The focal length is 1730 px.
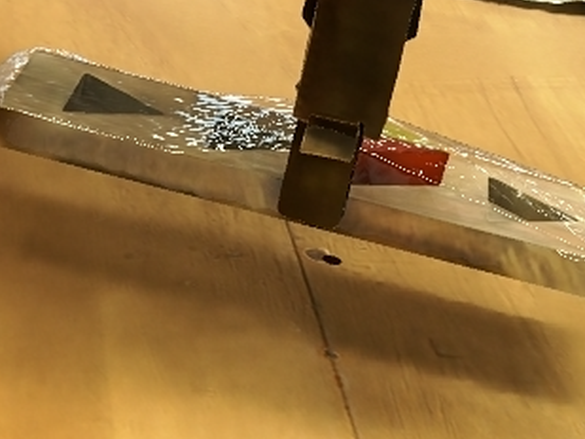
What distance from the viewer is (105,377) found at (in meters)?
0.530

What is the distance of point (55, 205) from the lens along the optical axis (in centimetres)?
62.3

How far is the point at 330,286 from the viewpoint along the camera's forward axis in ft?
2.023

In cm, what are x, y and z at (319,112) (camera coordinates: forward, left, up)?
(51.5, -0.8, 3.2)

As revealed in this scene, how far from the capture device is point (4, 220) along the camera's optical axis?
0.604 meters

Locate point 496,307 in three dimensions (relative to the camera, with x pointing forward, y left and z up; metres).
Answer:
(0.632, -0.075, -0.032)

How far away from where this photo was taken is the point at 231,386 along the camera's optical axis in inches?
21.36

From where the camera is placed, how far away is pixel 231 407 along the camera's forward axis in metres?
0.532

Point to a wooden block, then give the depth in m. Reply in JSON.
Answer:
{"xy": [455, 220], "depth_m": 0.560}

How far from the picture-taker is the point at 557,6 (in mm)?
968

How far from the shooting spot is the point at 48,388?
0.518 metres
